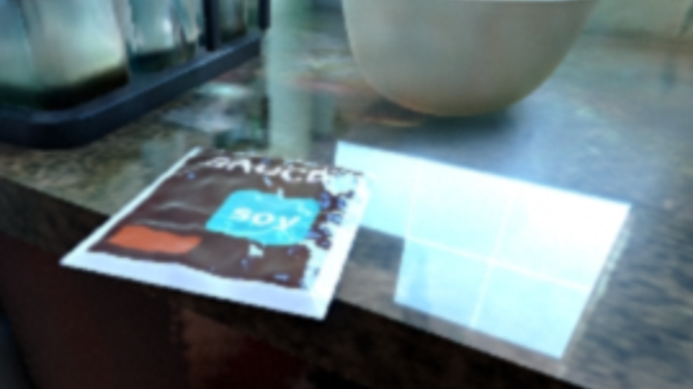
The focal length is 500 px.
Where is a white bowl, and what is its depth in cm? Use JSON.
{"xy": [434, 16], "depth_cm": 27.0}
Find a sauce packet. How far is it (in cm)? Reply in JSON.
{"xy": [220, 212], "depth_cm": 21.7}
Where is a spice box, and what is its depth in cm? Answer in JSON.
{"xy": [11, 47], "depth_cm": 26.5}
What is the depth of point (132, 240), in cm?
19.8
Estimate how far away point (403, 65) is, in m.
0.300
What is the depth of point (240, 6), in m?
0.437
